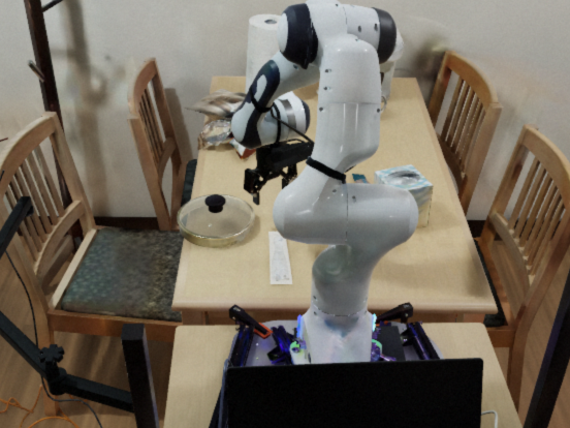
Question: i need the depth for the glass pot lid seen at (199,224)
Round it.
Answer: about 1.9 metres

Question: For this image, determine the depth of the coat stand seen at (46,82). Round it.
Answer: about 2.5 metres

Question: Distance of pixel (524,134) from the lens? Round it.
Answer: about 2.3 metres

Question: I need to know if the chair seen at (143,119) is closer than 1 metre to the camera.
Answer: no

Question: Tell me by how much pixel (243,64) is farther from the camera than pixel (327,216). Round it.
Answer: about 1.5 metres

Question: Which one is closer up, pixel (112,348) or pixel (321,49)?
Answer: pixel (321,49)

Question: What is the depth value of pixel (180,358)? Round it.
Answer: about 1.6 metres

